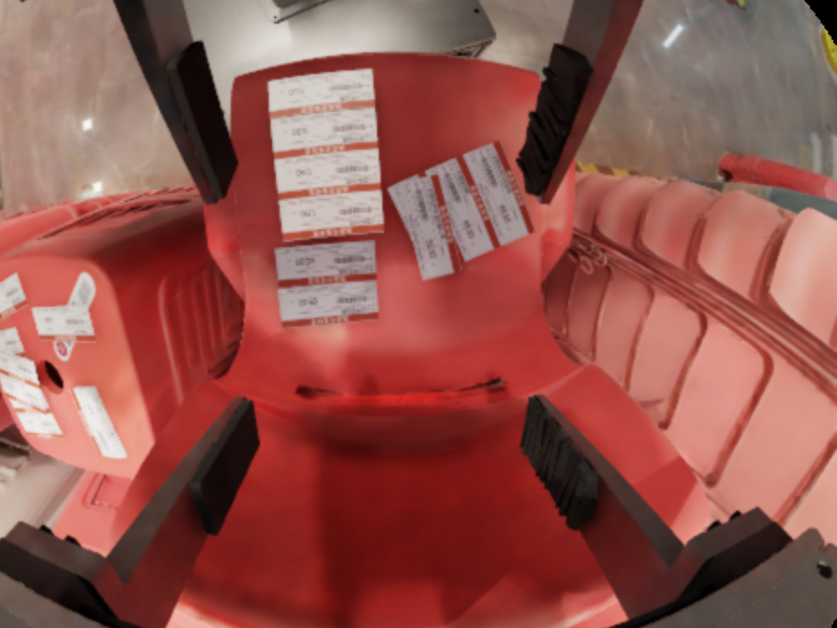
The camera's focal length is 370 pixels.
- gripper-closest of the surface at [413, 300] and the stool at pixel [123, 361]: the surface at [413, 300]
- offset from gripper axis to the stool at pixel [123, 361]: 247 mm to the left and 47 mm down
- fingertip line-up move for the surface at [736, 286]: 239 mm to the right and 49 mm up
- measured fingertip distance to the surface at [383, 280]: 242 mm
